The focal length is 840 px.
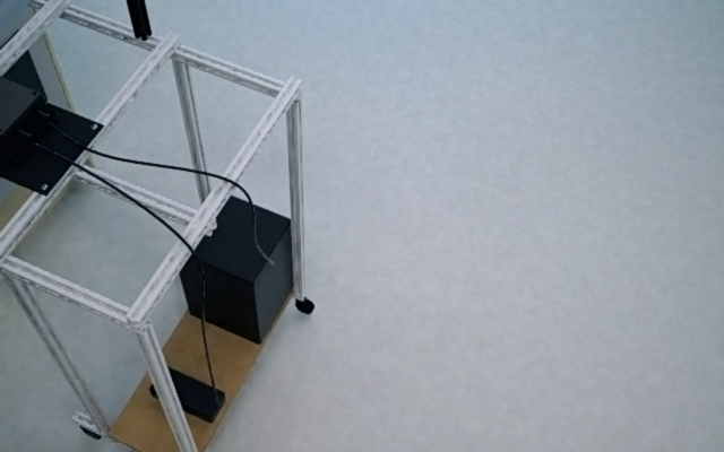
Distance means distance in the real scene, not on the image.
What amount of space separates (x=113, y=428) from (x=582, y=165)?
4.256 feet

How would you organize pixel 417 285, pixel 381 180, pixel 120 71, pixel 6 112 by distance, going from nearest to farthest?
1. pixel 6 112
2. pixel 417 285
3. pixel 381 180
4. pixel 120 71

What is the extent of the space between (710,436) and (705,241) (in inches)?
19.80

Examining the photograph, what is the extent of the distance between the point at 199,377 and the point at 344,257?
463 millimetres

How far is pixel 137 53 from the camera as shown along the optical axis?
2314 millimetres

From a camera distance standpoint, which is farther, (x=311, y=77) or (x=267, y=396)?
(x=311, y=77)

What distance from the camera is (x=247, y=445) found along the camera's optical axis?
1719 mm

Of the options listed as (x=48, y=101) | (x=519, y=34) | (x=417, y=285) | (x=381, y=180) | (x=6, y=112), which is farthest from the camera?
(x=519, y=34)

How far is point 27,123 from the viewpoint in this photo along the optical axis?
1.161m

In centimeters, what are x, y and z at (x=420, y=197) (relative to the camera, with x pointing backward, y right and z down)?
(-208.6, 14.4, -7.2)

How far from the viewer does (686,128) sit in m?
2.251

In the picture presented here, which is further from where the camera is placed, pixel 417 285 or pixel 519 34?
pixel 519 34

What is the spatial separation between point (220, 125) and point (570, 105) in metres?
0.941

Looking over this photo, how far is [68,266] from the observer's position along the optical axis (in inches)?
76.11

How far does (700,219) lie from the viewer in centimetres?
208.5

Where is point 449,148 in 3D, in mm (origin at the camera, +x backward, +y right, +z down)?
(-2176, 227, -200)

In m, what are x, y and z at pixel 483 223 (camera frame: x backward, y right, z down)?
(-2.051, 0.297, -0.007)

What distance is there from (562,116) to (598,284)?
1.690ft

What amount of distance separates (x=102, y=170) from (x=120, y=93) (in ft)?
2.882

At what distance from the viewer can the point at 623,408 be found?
1800mm

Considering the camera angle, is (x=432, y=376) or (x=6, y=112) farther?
(x=432, y=376)

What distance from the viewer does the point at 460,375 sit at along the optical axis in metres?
1.825

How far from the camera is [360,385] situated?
1802 millimetres
